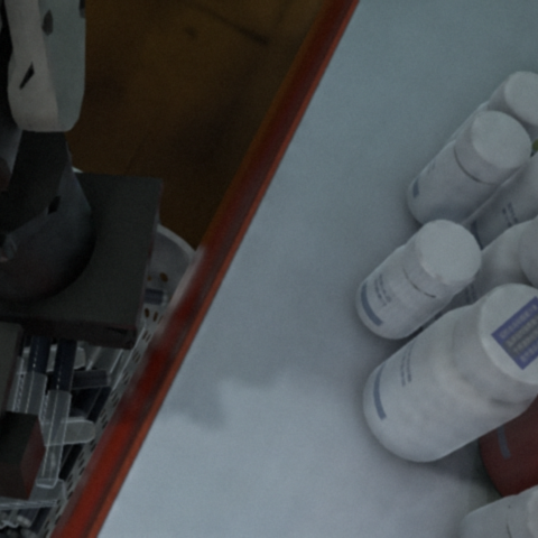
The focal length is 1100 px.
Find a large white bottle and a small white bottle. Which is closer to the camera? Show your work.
Large white bottle: at (501, 360), depth ≈ 37.9 cm
Small white bottle: at (497, 156), depth ≈ 45.6 cm
Depths: 37.9 < 45.6
Closer: large white bottle
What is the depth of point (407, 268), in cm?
43.9
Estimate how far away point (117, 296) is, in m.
0.43
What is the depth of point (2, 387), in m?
0.41
